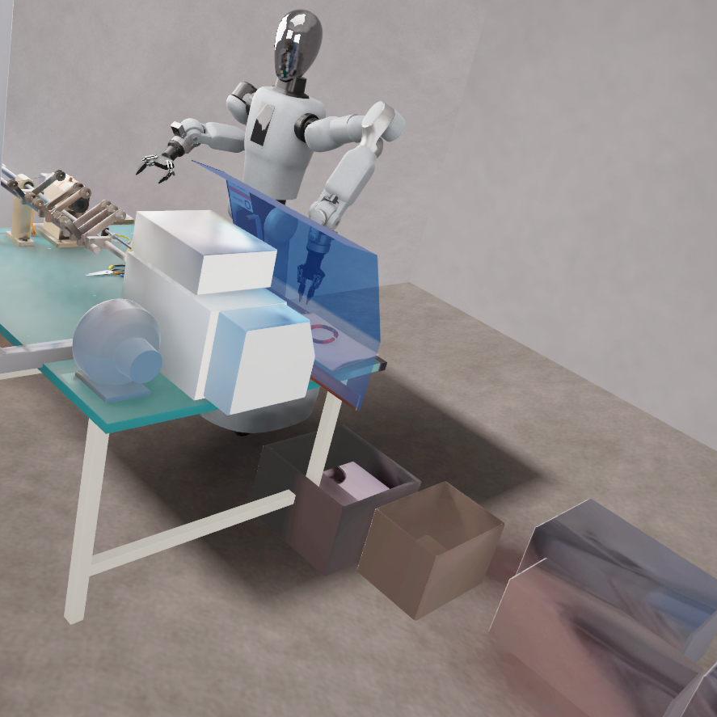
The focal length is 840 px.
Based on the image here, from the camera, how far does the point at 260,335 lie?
6.760 feet

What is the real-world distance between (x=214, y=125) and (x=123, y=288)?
125.6cm

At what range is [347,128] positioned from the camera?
109.01 inches

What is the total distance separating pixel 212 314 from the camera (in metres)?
2.08

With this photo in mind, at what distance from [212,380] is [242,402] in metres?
0.10

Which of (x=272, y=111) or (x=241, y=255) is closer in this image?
(x=241, y=255)

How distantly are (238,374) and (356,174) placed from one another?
876 mm

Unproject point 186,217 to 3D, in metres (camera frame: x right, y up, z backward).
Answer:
(-0.471, 0.387, -2.303)

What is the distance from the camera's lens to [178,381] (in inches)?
86.75

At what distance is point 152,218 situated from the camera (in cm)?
222.1

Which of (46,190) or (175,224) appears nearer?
(175,224)

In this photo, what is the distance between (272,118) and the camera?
2985 mm

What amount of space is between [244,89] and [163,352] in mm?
1344

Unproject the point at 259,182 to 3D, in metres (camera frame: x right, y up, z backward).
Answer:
(-0.361, 0.646, -3.081)

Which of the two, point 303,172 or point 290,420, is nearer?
point 303,172

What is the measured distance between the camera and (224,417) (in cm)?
333.0

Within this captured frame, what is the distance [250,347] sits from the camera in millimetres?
2054
